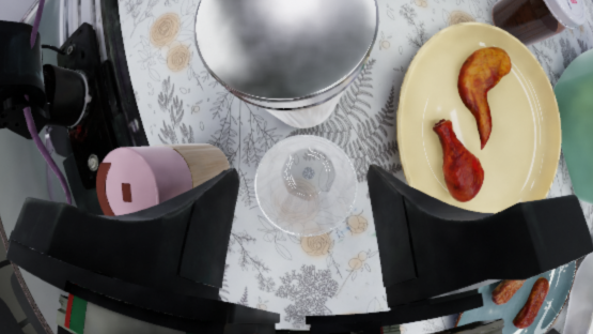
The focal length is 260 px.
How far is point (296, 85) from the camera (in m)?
0.069
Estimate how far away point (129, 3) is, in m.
0.211
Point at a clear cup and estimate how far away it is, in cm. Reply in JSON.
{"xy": [290, 173], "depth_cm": 21.1}
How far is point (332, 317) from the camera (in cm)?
6.7
